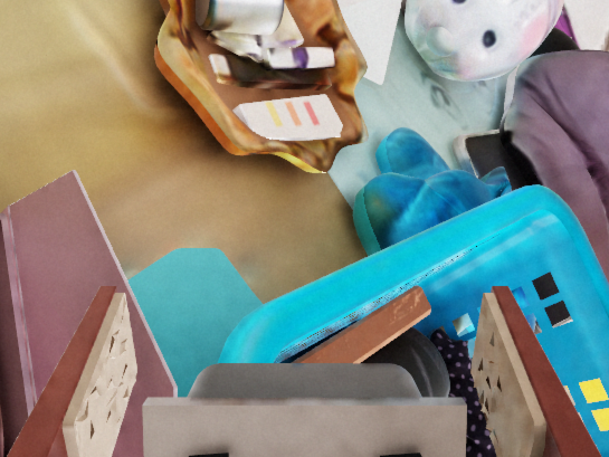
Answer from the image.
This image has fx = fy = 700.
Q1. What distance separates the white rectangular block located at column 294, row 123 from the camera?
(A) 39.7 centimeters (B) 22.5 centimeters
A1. (A) 39.7 centimeters

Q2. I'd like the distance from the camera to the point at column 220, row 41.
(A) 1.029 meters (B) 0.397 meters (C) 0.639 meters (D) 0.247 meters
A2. (B) 0.397 meters

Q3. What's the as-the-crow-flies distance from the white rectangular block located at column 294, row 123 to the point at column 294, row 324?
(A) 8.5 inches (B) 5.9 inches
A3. (A) 8.5 inches

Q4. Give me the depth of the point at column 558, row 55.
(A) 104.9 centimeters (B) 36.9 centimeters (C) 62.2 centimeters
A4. (C) 62.2 centimeters

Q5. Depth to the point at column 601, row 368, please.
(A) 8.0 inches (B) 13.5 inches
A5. (B) 13.5 inches

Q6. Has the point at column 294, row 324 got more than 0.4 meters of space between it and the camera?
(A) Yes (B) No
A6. (B) No

